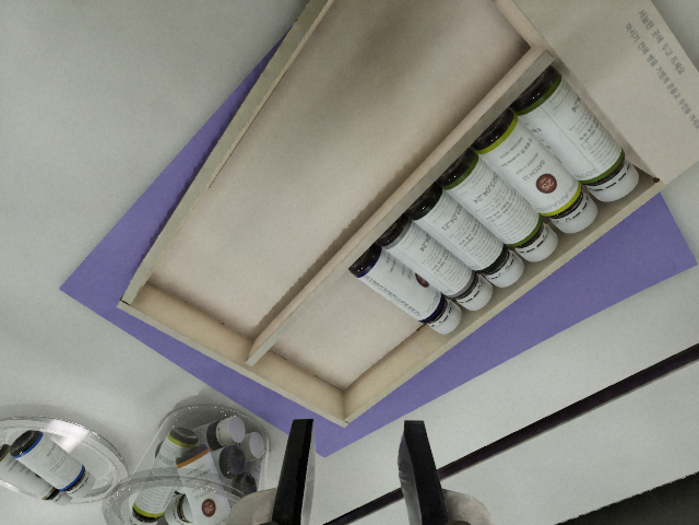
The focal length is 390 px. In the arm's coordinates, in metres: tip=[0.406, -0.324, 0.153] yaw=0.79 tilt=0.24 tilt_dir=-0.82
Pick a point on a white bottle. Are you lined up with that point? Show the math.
White bottle: at (430, 207)
Where the gripper would land: (354, 272)
Error right in the picture ≈ 0.038 m
Error up in the picture ≈ 0.042 m
Picture right, in the arm's axes = (cos(yaw), sin(yaw)) = (cos(0.79), sin(0.79)) = (0.704, 0.710)
Picture up, in the arm's axes = (-sin(yaw), cos(yaw)) = (-0.710, 0.704)
Move = error right × picture right + error up × picture up = 0.038 × (0.704, 0.710) + 0.042 × (-0.710, 0.704) = (-0.003, 0.057) m
Goal = tip + move = (0.406, -0.324) + (-0.003, 0.057) = (0.403, -0.267) m
Distance to move = √((-0.003)² + 0.057²) = 0.057 m
Lined up (within 0.02 m)? 0.057 ≥ 0.02, so no
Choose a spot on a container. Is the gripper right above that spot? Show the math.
Container: at (236, 453)
Where the gripper would land: (354, 272)
Error right in the picture ≈ -0.090 m
Error up in the picture ≈ -0.158 m
Picture right, in the arm's axes = (cos(yaw), sin(yaw)) = (cos(0.79), sin(0.79)) = (0.704, 0.710)
Picture up, in the arm's axes = (-sin(yaw), cos(yaw)) = (-0.710, 0.704)
Move = error right × picture right + error up × picture up = -0.090 × (0.704, 0.710) + (-0.158) × (-0.710, 0.704) = (0.049, -0.175) m
Goal = tip + move = (0.406, -0.324) + (0.049, -0.175) = (0.455, -0.499) m
Distance to move = √(0.049² + (-0.175)²) = 0.182 m
Lined up (within 0.02 m)? 0.182 ≥ 0.02, so no
